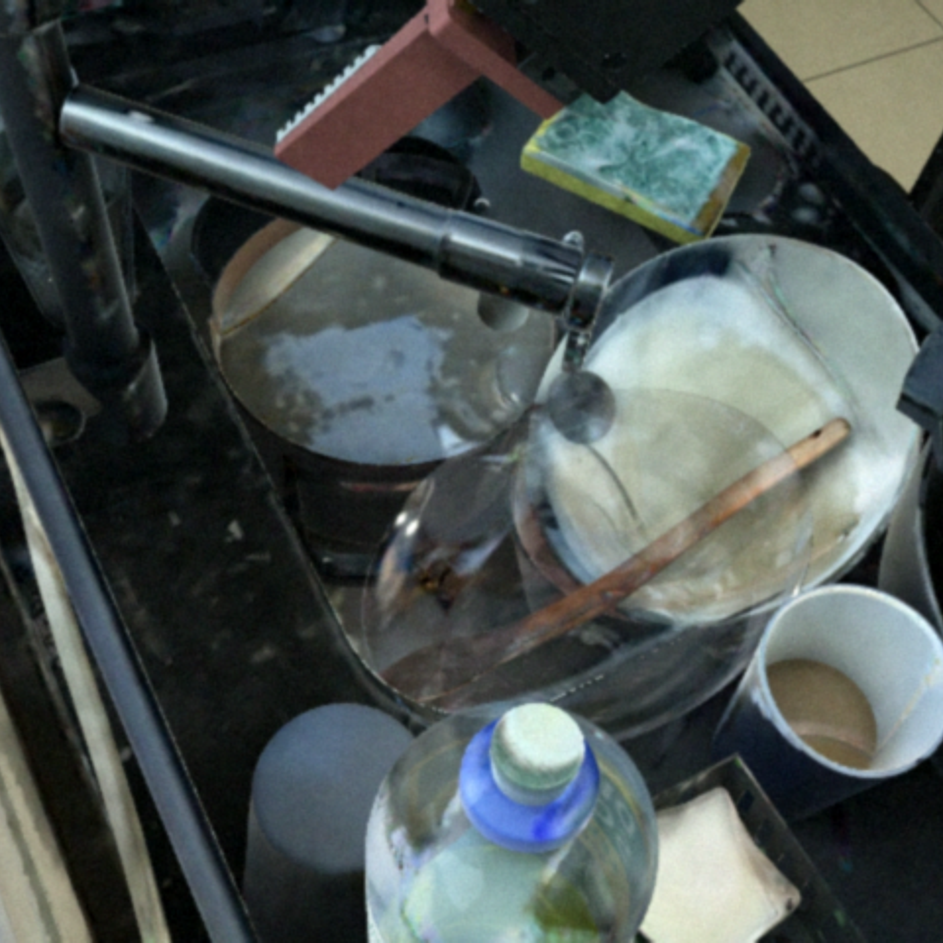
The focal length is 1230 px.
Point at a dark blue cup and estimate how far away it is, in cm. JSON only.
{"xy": [818, 708], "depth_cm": 53.8}
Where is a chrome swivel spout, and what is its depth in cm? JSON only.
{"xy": [199, 158], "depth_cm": 37.5}
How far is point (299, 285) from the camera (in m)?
0.74
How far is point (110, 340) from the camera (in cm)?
47.2
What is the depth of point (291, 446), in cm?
66.6
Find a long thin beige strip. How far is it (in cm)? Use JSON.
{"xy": [146, 914], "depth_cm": 34.4}
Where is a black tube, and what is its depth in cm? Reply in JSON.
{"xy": [81, 268], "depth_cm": 43.3}
